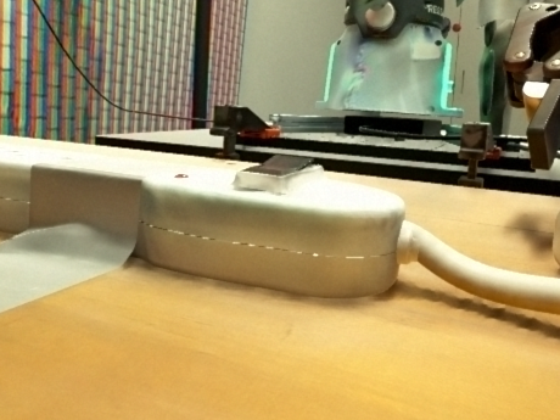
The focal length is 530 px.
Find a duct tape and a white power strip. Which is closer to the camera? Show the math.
Duct tape: at (88, 236), depth ≈ 17.8 cm
White power strip: at (356, 228), depth ≈ 14.9 cm
Compare the depths: 14.9 < 17.8
Closer to the camera: white power strip
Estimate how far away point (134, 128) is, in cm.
141.0
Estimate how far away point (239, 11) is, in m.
1.853
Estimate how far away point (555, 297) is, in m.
0.135
